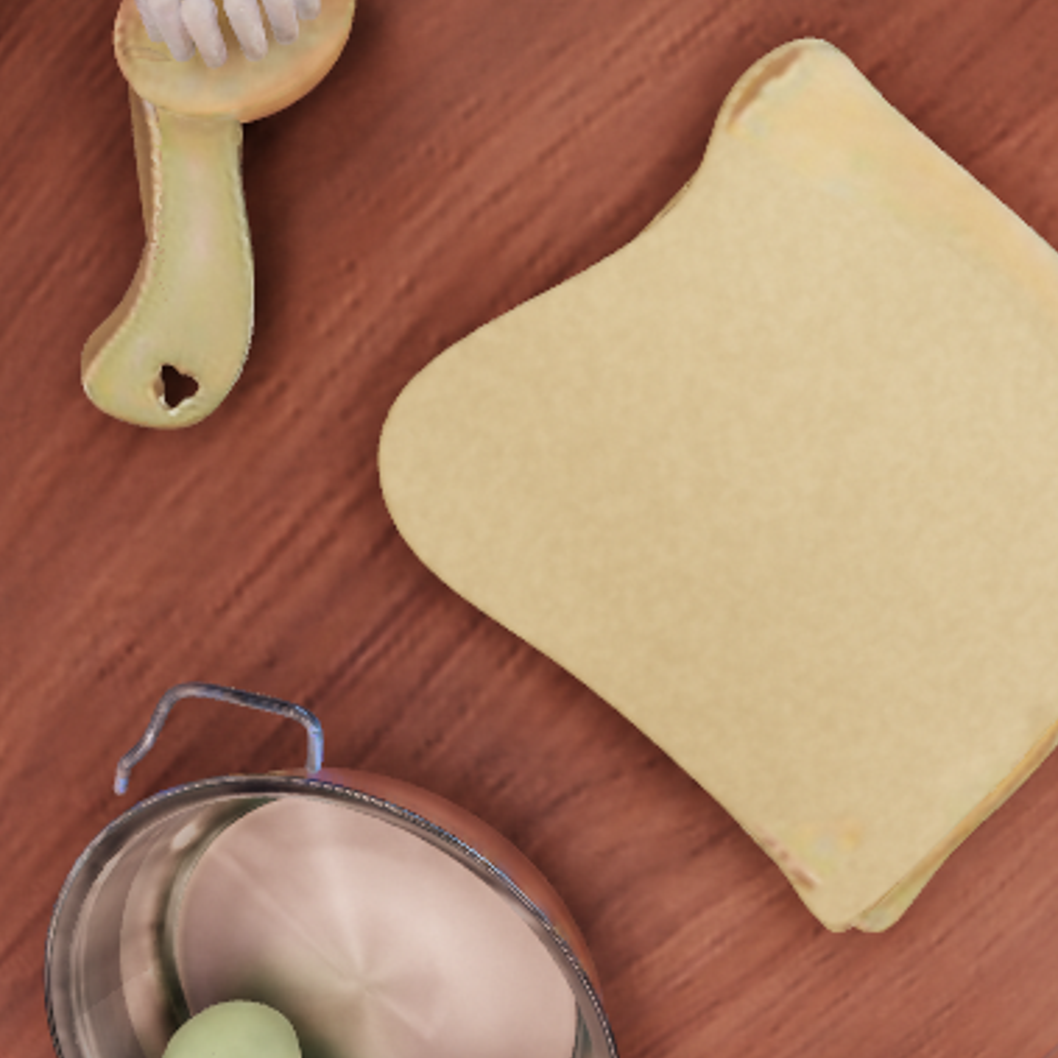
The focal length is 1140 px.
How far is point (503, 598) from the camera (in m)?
0.172
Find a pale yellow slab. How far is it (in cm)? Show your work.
Position in the image: (827, 618)
Endpoints: (607, 700), (1038, 235)
Size in the image = sqrt((1038 - 607)^2 + (700 - 235)^2) = 634 px
Actual size: about 9.7 cm
Depth = focal length * actual size / size in the image = 1140 * 9.7 / 634 = 17.4 cm
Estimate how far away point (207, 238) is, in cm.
17.2
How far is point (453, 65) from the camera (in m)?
0.182
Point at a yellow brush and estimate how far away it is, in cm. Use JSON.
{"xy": [244, 46], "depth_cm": 15.9}
